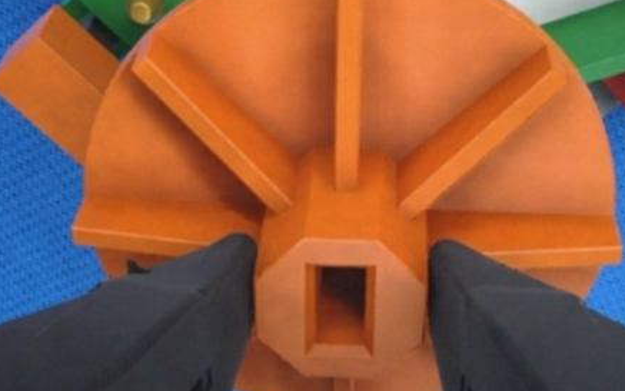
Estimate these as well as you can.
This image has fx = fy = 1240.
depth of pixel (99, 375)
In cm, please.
10.5 centimeters

